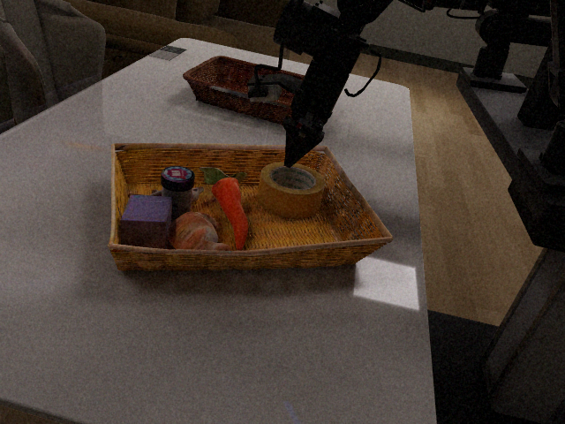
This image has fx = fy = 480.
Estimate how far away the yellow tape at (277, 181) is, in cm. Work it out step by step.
Physical span ≈ 10.8 cm
Edge pixels: (258, 185), (322, 195)
Apparent span = √((322 − 258)² + (195 − 185)²) = 65 px
Depth = focal length × physical span / apparent span = 480 × 10.8 / 65 = 79.8 cm
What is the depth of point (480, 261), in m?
2.167
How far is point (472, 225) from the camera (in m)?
2.422
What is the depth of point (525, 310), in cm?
110.9
